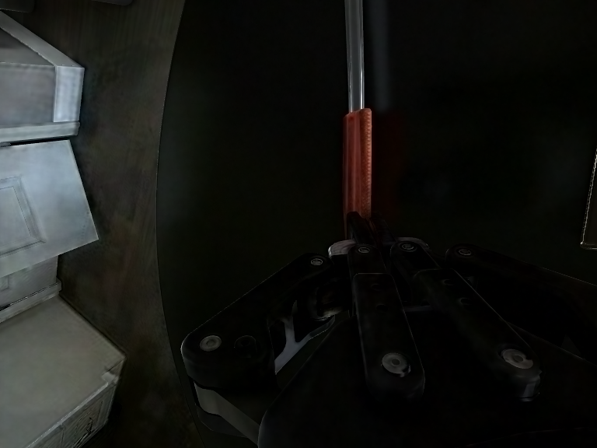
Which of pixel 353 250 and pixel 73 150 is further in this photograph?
pixel 73 150

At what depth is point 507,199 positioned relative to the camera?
0.585 ft

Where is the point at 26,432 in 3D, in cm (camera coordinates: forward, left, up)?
(140.9, 113.0, -86.6)

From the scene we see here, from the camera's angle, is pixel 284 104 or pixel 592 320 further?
pixel 284 104

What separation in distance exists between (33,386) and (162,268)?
70.12 inches

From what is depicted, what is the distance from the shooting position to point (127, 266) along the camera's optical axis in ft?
5.205

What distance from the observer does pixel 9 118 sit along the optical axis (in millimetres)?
1190

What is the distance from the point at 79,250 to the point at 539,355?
78.68 inches

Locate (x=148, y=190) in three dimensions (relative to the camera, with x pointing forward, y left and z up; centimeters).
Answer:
(136.5, 60.2, 13.6)

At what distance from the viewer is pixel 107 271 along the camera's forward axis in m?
1.666

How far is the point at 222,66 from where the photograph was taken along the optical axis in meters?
0.222

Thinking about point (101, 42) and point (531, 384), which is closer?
point (531, 384)

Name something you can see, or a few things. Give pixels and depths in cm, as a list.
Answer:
- red utensil (357, 197): 16.2 cm

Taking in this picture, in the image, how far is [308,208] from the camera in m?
0.230

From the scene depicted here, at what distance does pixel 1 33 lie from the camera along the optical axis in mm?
1242

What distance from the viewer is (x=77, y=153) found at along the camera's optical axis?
147.7 cm

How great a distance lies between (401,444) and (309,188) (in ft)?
0.571

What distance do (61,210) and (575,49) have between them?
5.494 ft
